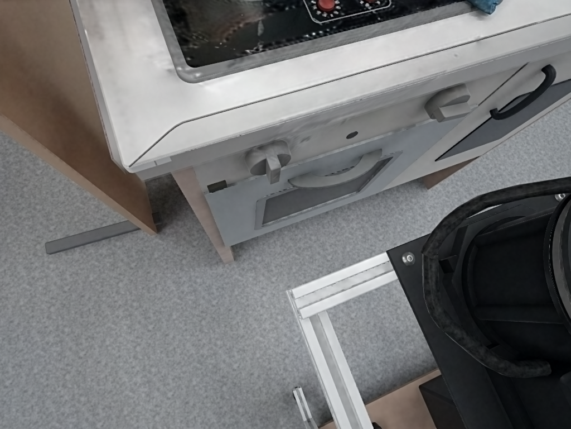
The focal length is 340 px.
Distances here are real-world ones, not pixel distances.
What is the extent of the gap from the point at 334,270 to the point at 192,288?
1.225 feet

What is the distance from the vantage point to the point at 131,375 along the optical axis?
782 millimetres

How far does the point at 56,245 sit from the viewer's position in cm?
82.2

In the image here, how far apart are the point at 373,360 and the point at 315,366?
27.60 inches

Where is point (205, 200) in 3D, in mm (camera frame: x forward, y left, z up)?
(355, 85, 14)

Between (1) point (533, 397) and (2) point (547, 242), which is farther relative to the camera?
(1) point (533, 397)

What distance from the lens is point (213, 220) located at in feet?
1.436

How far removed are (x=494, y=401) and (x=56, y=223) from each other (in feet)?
3.169

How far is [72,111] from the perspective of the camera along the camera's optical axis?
0.512 metres

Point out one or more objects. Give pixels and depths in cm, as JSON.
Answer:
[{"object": "oven knob", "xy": [275, 153], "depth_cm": 27.2}, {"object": "toy oven door", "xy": [317, 194], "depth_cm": 51.1}]

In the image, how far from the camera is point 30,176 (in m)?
0.876

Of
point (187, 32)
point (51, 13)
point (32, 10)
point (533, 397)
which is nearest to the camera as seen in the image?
point (533, 397)

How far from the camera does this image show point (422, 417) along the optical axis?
74.3cm

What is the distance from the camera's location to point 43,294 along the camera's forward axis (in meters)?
0.807

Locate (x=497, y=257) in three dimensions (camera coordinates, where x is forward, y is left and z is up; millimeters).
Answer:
(185, -117, -24)

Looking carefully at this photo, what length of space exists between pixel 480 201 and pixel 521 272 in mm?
45

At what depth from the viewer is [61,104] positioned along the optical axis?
473mm

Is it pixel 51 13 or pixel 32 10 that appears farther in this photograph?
pixel 51 13
